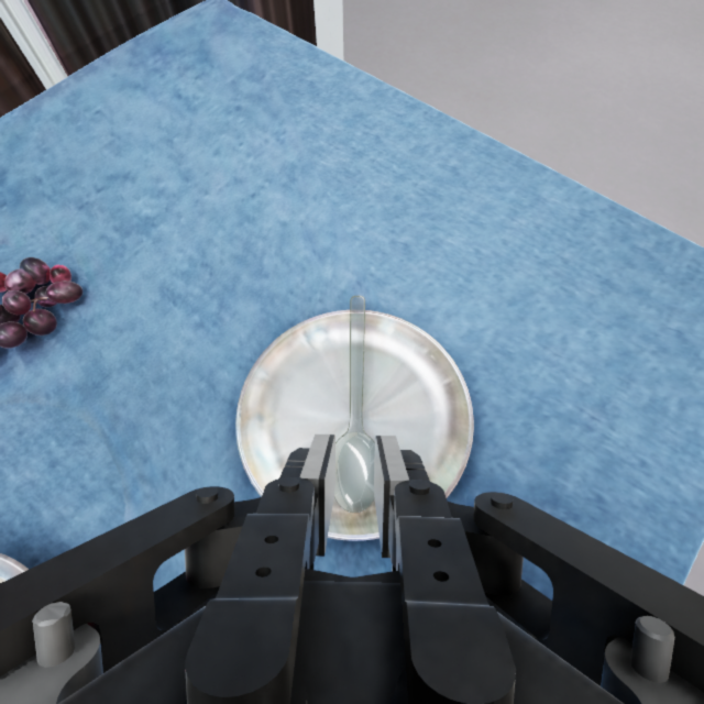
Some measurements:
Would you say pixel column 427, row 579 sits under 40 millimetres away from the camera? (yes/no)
No.
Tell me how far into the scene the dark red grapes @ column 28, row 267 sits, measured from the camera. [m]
0.307 metres or so.
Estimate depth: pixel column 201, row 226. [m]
0.350 metres, roughly.
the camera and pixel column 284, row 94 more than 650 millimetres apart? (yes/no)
No.
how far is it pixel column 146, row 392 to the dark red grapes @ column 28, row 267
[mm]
Around 119 millimetres.
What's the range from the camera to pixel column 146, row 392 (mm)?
Depth: 292 millimetres.
